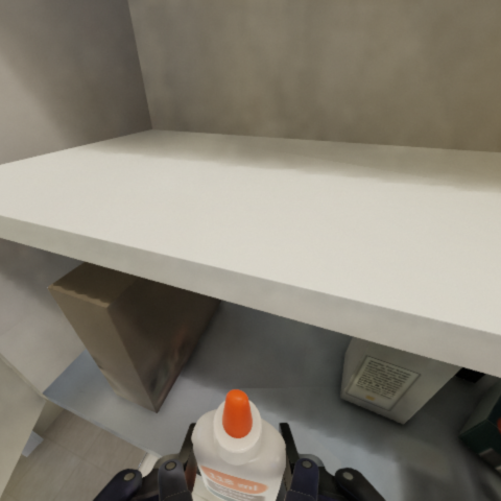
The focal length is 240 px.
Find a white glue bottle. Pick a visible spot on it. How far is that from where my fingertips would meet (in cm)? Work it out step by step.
Where the fingertips would meet: at (238, 434), depth ≈ 16.5 cm
White glue bottle: at (260, 453), depth ≈ 12.7 cm
Ahead = object depth - fingertip depth = 12.7 - 16.5 = -3.8 cm
Right of the fingertips ≈ 1.2 cm
Down from the fingertips ≈ -2.0 cm
Total distance = √(ahead² + right² + down²) = √((-3.8)² + 1.2² + (-2.0)²) = 4.5 cm
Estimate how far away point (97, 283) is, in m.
0.17
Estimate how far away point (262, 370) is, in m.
0.29
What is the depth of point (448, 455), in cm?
22.2
